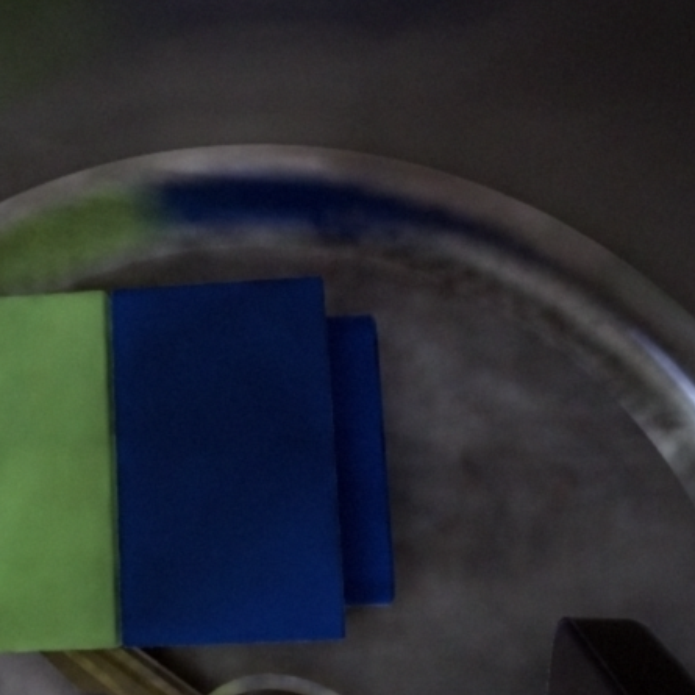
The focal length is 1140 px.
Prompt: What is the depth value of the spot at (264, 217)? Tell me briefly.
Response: I'd estimate 13.2 cm.

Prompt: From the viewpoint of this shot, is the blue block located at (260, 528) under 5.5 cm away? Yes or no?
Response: No.

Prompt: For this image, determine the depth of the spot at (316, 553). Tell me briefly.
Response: Somewhere near 9.6 cm.

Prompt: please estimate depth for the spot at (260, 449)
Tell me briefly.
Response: 9.8 cm, roughly.

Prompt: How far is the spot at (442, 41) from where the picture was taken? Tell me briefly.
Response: Close to 9.0 cm.

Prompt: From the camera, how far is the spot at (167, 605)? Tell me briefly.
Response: 9.5 cm.

